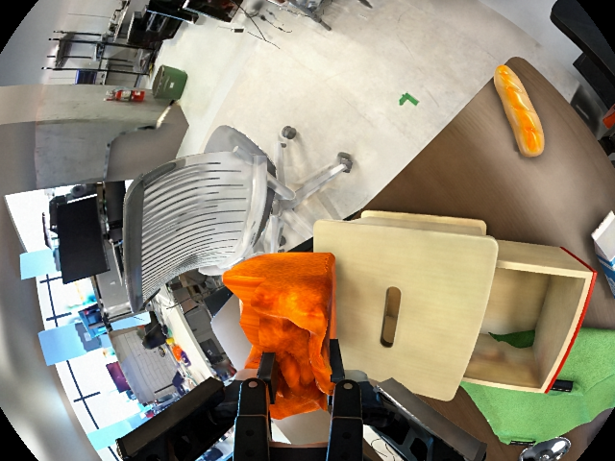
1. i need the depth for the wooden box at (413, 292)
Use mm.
166 millimetres
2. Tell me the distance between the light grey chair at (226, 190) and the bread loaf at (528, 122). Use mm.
608 millimetres
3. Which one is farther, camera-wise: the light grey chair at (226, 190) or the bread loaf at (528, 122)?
the light grey chair
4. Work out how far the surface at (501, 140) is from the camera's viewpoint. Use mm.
186 millimetres
